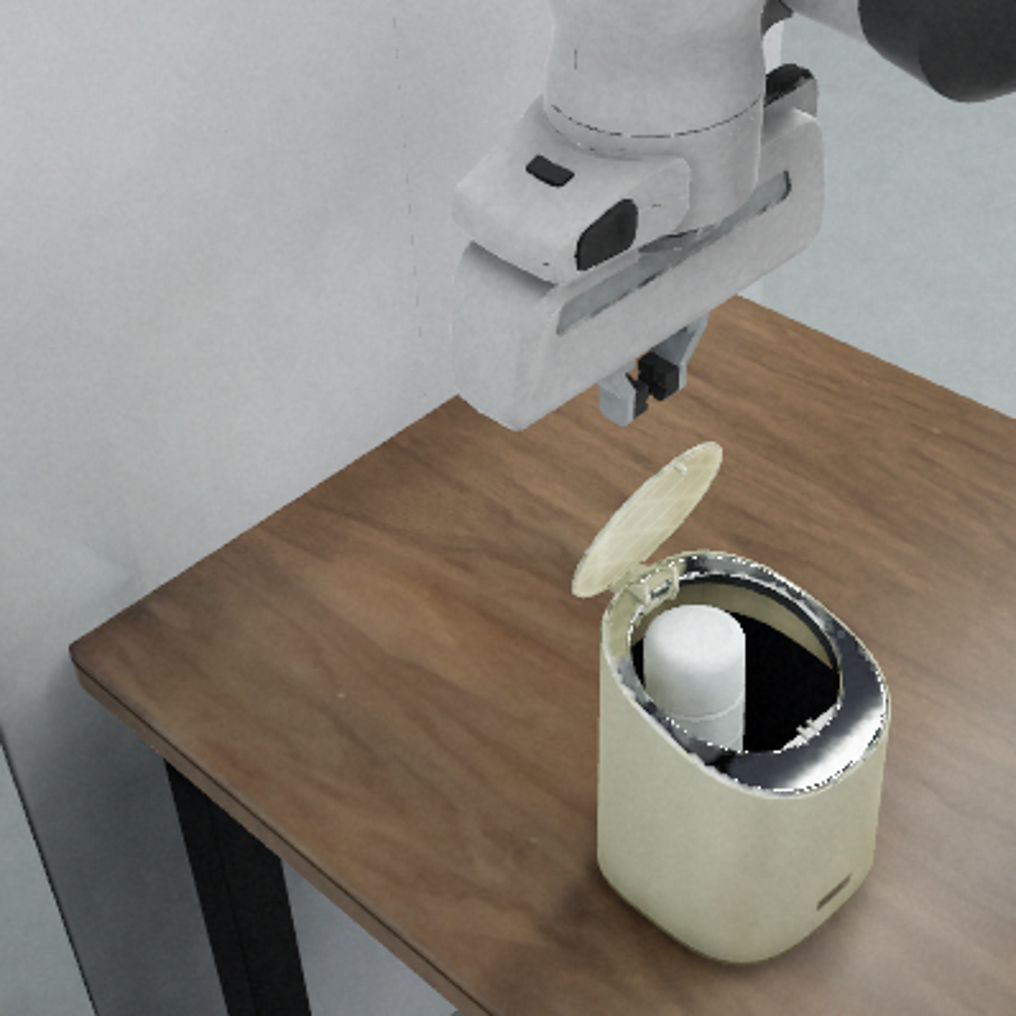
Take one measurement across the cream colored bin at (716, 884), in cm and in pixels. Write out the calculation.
Physical span ≈ 26.8 cm
Opposite edges: (712, 441), (761, 962)
Span in pixels = √((761 − 712)² + (962 − 441)²) = 523 px
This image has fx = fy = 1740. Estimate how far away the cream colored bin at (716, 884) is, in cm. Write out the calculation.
Depth = focal length × physical span ÷ span in pixels = 1740 × 26.8 ÷ 523 = 89.2 cm
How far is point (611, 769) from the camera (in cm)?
89.3
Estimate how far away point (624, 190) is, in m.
0.68
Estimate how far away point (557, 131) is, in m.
0.70
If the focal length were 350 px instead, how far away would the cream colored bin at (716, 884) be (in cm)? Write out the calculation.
Depth = focal length × physical span ÷ span in pixels = 350 × 26.8 ÷ 523 = 17.9 cm
